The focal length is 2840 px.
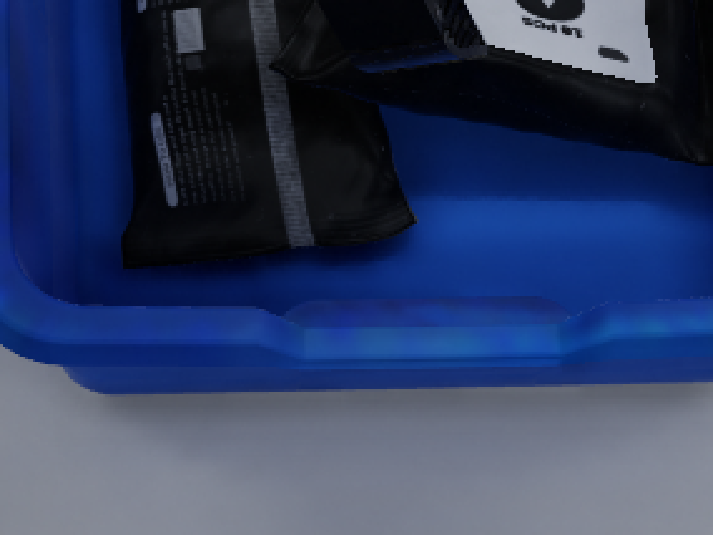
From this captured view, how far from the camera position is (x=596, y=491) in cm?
78.7

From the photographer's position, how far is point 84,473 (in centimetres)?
78.3

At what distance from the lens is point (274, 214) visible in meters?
0.810

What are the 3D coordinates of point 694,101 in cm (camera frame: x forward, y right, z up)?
(82.4, 9.8, 4.8)

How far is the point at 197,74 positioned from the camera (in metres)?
0.807

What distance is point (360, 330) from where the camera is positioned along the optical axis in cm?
73.0

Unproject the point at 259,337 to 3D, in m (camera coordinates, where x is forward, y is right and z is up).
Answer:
(0.717, -0.024, -0.018)

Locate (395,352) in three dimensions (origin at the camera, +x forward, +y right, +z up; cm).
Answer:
(72.8, 1.0, -2.2)

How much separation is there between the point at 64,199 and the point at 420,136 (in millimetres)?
109

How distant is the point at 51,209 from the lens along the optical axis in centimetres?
78.0

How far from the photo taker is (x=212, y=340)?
0.716m

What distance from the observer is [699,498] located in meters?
0.787

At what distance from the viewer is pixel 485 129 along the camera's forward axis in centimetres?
84.1
